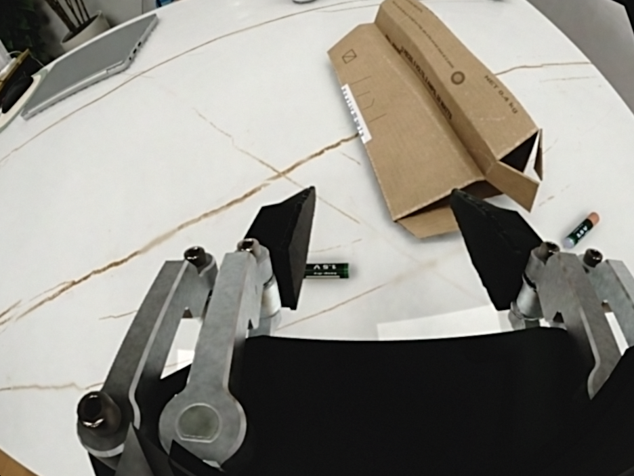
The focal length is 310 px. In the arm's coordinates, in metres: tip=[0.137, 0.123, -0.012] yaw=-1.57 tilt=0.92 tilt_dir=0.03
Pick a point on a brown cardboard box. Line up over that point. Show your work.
Brown cardboard box: at (460, 126)
Going straight down, the gripper lands at: (377, 255)
Error right in the image ≈ 0.055 m
Error up in the image ≈ 0.070 m
Image right, in the arm's axes = (cos(yaw), sin(yaw)) = (cos(-1.57), sin(-1.57)) = (0.001, -1.000)
Image up, in the arm's axes = (-sin(yaw), cos(yaw)) = (1.000, 0.001)
Move = error right × image right + error up × image up = 0.055 × (0.001, -1.000) + 0.070 × (1.000, 0.001) = (0.070, -0.055) m
Goal = tip + move = (0.137, 0.123) + (0.070, -0.055) = (0.207, 0.068) m
Distance to move = √(0.070² + (-0.055)²) = 0.089 m
Lined up to begin with (within 0.02 m)? 0.089 ≥ 0.02, so no
